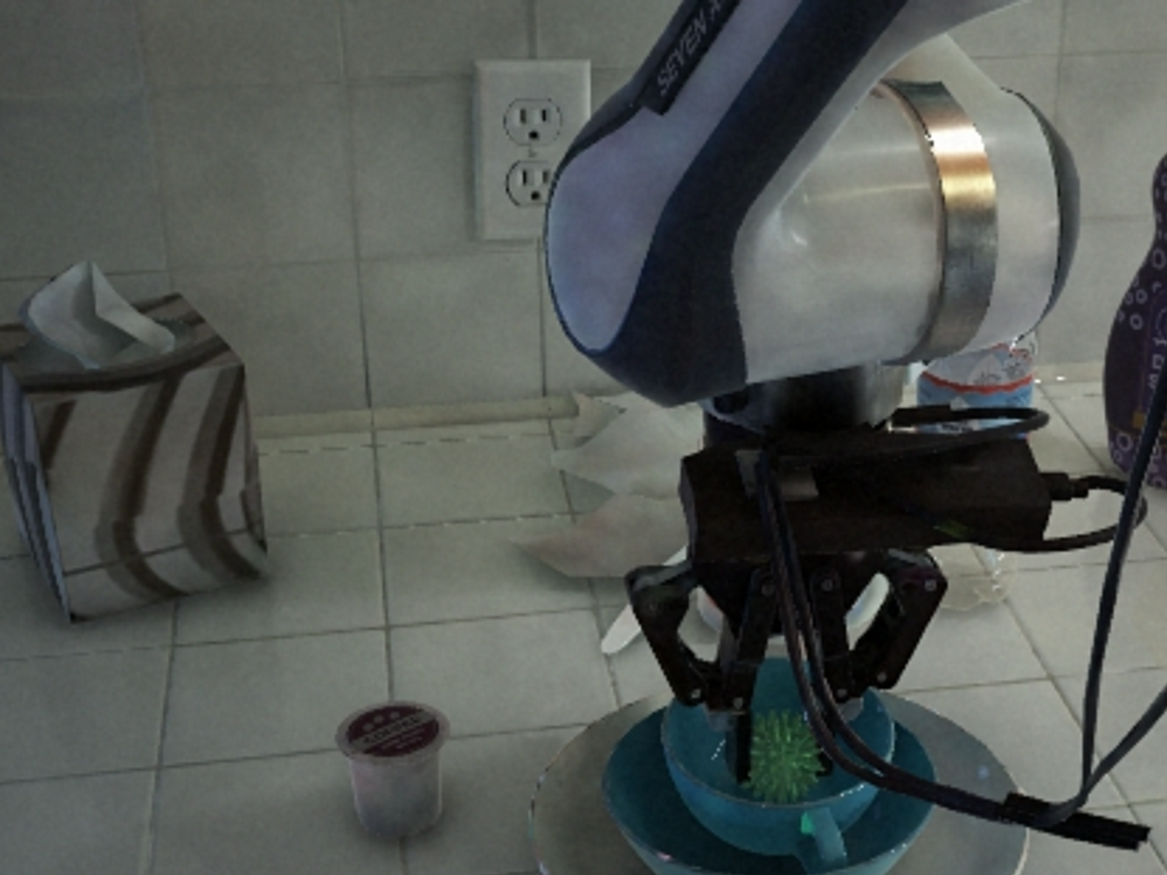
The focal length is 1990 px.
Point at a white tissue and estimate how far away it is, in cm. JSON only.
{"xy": [74, 296], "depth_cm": 105.4}
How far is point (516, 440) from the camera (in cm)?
127.1
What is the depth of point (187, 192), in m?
1.19
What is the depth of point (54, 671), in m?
1.02
